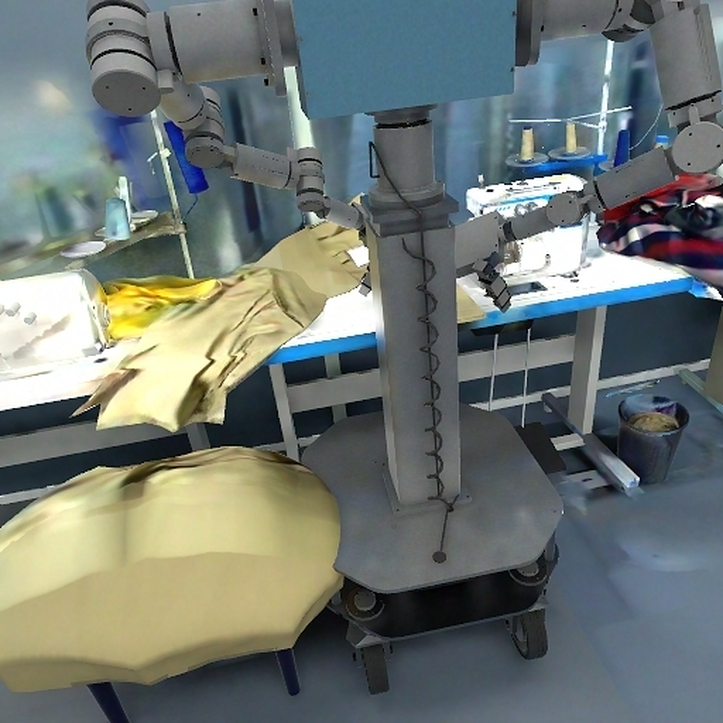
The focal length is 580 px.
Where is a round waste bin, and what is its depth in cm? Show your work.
Location: (644, 445)
Edge pixels: (650, 484), (654, 395)
Apparent size = √((654 - 650)² + (484 - 395)²) = 89 px
Real size ≈ 28.5 cm
Distance from the camera = focal length × real size / apparent size = 580 × 28.5 / 89 = 185.7 cm
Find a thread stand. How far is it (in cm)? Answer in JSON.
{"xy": [606, 165], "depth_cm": 173.6}
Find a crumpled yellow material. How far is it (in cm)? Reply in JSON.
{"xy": [127, 317], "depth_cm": 151.3}
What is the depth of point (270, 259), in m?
1.747
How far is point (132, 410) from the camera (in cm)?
133.1
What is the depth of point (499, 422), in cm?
154.2
